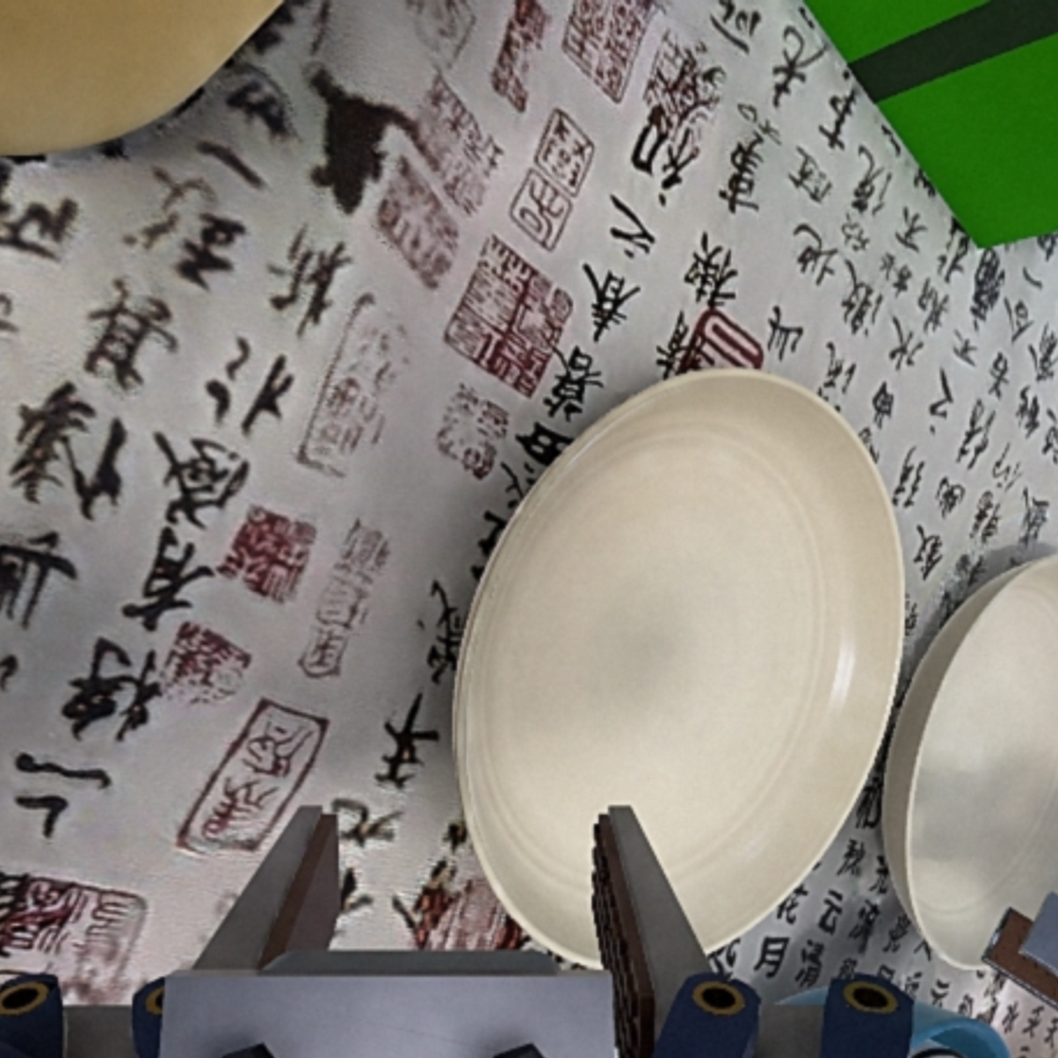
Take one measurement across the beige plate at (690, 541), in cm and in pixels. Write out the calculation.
True size ≈ 19.3 cm
Opposite edges: (580, 962), (776, 373)
Size in pixels = √((776 − 580)² + (962 − 373)²) = 621 px
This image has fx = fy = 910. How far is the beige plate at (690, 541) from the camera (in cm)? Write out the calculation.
Depth = focal length × true size ÷ size in pixels = 910 × 19.3 ÷ 621 = 28.3 cm
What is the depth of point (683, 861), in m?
0.324
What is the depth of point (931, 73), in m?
0.309
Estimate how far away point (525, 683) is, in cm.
27.6
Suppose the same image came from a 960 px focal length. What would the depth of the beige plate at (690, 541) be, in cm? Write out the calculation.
Depth = focal length × true size ÷ size in pixels = 960 × 19.3 ÷ 621 = 29.8 cm
